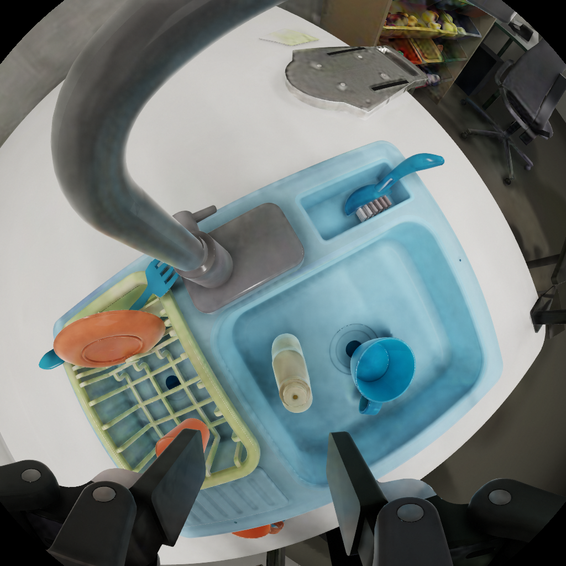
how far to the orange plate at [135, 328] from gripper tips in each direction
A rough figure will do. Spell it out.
Left: ten centimetres, up: four centimetres, forward: seven centimetres.

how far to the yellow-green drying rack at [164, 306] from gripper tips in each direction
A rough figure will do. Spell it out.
Left: eight centimetres, up: five centimetres, forward: nine centimetres.

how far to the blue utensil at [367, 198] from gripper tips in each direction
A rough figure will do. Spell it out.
Right: eight centimetres, up: fourteen centimetres, forward: eleven centimetres.

